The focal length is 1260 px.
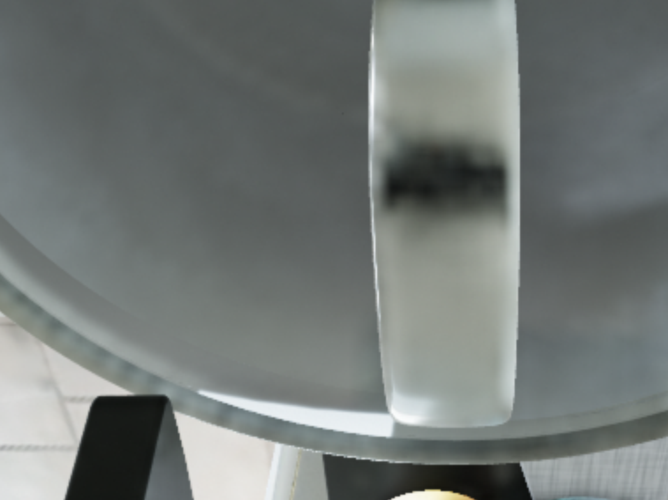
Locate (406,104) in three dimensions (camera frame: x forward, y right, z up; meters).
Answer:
(0.127, 0.007, 0.015)

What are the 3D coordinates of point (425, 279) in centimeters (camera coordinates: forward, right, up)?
(13.8, 1.0, -0.3)

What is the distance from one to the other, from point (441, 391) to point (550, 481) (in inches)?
24.23

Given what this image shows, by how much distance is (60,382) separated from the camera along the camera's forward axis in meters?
1.954

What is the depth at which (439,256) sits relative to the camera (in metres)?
0.136

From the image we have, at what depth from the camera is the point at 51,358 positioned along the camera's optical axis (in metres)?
1.912

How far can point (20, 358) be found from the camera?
191.7 centimetres

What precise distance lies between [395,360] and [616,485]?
2.063ft

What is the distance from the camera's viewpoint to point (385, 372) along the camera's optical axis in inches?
5.98

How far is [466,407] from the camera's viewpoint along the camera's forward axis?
0.156 metres

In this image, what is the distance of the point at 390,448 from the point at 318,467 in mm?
1479

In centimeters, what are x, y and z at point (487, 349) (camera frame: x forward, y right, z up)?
(14.6, 1.8, -1.1)

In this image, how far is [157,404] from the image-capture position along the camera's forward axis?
0.122m

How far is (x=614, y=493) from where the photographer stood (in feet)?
2.464

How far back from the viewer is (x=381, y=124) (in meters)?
0.128
